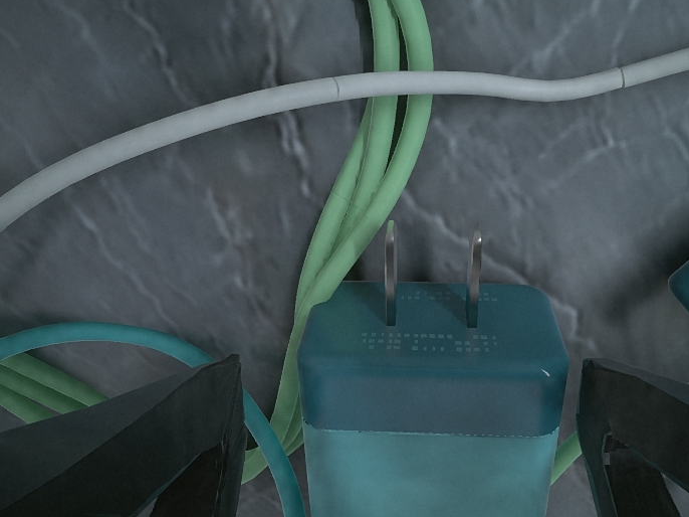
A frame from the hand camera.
Question: distance gripper fingertips→the teal charging cable at <79, 329> in mm? Reply in plain English.
Answer: The teal charging cable at <79, 329> is located 63 millimeters from the end effector's fingertips.

Question: distance gripper fingertips→the white charging cable at <536, 90> in mm? Reply in plain English.
Answer: The white charging cable at <536, 90> is located 51 millimeters from the end effector's fingertips.

Question: distance gripper fingertips→pixel <656, 291> in mm? Reply in plain English.
Answer: Pixel <656, 291> is located 50 millimeters from the end effector's fingertips.

